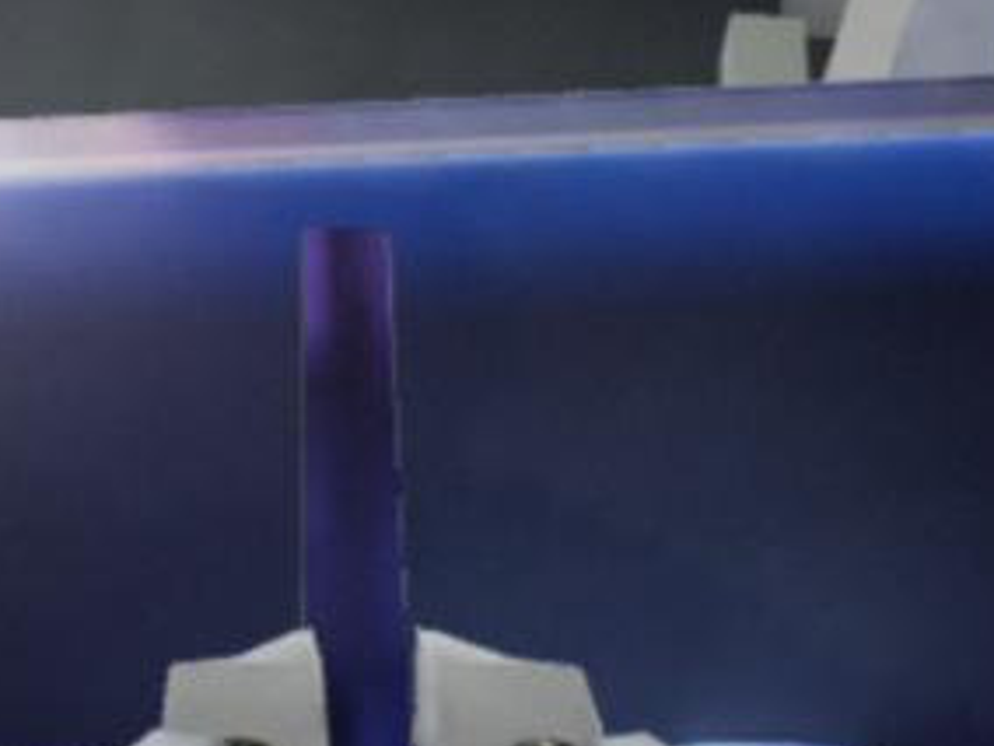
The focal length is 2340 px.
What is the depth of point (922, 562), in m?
0.490
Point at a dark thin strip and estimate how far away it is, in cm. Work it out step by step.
Position in the image: (341, 408)
Edges: (301, 530), (402, 525)
Size in the image = sqrt((402 - 301)^2 + (530 - 525)^2) = 101 px
Real size ≈ 1.0 cm
Depth = focal length * real size / size in the image = 2340 * 1.0 / 101 = 23.2 cm
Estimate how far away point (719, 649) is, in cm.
52.0
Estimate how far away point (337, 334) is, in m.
0.265
